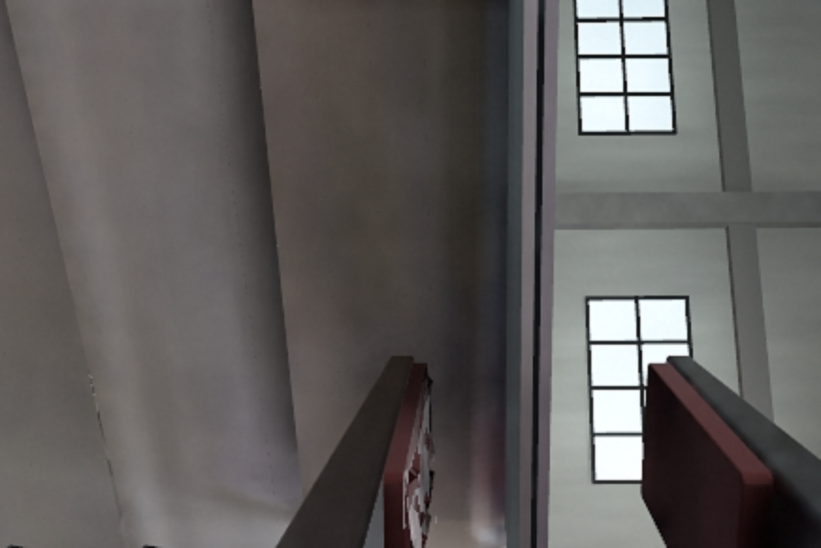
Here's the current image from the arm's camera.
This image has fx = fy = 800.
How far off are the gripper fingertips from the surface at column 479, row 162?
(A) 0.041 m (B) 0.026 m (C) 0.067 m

A

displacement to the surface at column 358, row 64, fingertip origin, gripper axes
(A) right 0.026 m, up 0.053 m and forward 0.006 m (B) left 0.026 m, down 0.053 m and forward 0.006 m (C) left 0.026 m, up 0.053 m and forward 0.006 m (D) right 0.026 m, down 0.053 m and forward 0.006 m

C

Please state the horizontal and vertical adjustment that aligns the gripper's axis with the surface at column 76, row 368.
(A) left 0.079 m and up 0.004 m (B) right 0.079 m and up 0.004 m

A

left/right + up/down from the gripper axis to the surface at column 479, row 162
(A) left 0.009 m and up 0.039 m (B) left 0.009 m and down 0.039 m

A

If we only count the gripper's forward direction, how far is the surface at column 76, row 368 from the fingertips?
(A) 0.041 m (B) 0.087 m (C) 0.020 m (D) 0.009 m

C

